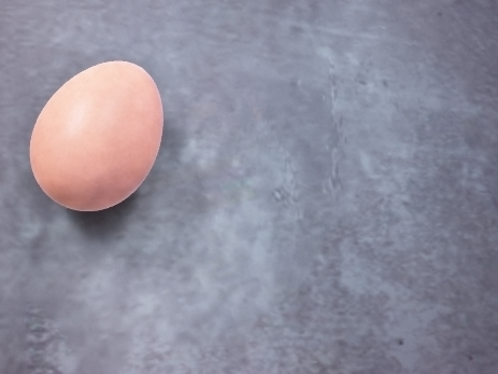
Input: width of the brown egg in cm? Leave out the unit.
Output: 4.1
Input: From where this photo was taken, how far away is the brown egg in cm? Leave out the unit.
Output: 18.8
